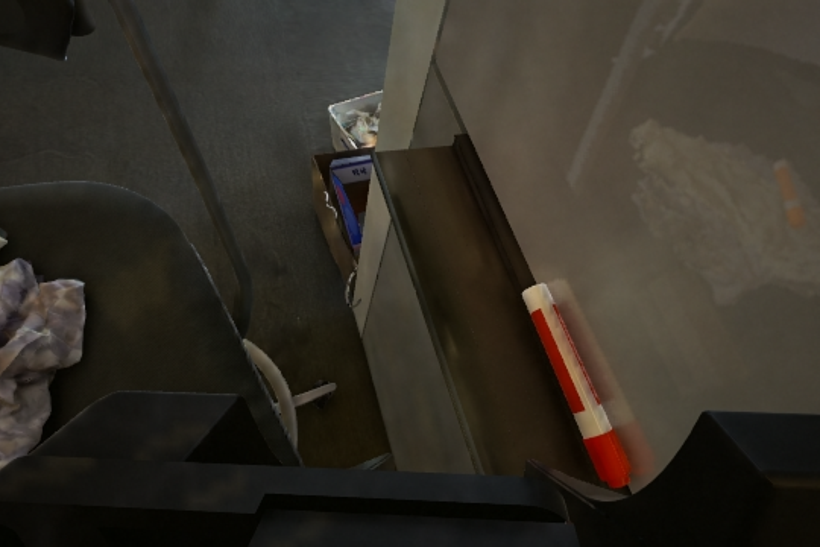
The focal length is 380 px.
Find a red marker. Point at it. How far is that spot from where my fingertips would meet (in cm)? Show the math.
Where the fingertips would meet: at (459, 465), depth: about 14.9 cm
Red marker: at (539, 304), depth: about 23.9 cm
Ahead = object depth - fingertip depth = 23.9 - 14.9 = 9.0 cm
Right of the fingertips: about 5.5 cm
Down from the fingertips: about -5.5 cm
Total distance = sqrt(ahead^2 + right^2 + down^2) = sqrt(9.0^2 + 5.5^2 + (-5.5)^2) = 11.9 cm
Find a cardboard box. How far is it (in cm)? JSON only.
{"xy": [322, 167], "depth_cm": 111.5}
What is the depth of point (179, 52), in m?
1.411
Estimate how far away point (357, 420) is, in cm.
103.3
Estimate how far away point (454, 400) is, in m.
0.225
